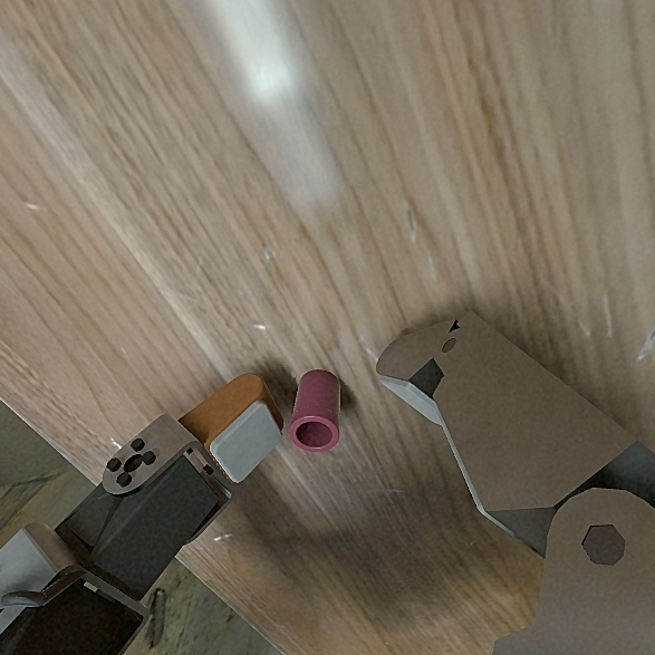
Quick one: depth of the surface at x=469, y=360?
around 9.6 cm
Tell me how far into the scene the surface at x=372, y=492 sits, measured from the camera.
around 20.2 cm
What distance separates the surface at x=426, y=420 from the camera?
around 17.5 cm
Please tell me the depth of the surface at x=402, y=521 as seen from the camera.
around 21.3 cm
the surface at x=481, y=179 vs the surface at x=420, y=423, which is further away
the surface at x=420, y=423
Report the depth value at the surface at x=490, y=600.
around 25.0 cm
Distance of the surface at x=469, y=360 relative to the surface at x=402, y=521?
around 15.2 cm
